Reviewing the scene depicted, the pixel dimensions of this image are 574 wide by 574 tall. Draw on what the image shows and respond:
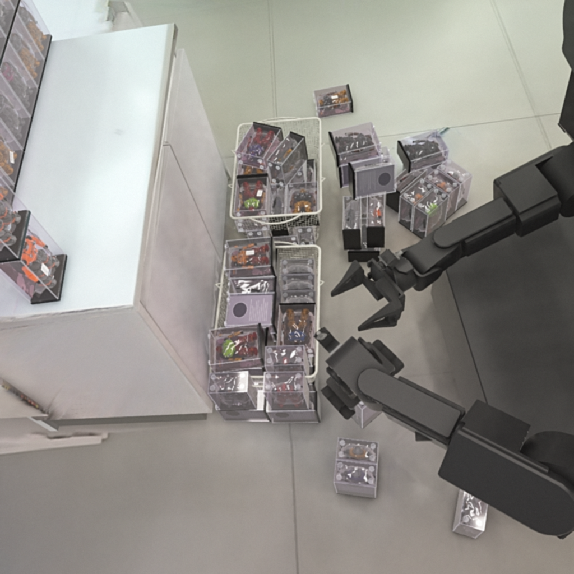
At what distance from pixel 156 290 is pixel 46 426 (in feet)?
2.083

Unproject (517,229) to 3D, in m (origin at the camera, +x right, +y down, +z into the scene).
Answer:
(0.440, -0.110, 1.082)

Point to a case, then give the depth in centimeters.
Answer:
[37, 267], 82.3 centimeters

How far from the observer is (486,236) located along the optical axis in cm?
106.2

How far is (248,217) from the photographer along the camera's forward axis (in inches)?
57.97

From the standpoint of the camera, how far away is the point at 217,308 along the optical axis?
1345mm

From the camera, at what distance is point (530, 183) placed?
104.8 centimetres

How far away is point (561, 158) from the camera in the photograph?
40.98 inches

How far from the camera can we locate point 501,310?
1141 mm

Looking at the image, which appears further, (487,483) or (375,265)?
(375,265)

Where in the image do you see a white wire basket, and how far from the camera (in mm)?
[319,274], 1354 mm

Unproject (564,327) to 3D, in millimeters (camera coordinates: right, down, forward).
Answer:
(540, 78, 1106)

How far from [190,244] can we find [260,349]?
0.268 metres

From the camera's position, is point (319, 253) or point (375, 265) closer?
point (375, 265)

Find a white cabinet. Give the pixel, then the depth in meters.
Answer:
(209,170), 1.417 meters

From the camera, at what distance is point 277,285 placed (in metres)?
1.357

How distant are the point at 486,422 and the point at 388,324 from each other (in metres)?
0.344

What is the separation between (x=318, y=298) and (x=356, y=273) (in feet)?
0.811

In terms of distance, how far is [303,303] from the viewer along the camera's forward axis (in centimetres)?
131.3

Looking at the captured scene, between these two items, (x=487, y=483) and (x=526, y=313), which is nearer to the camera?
(x=487, y=483)
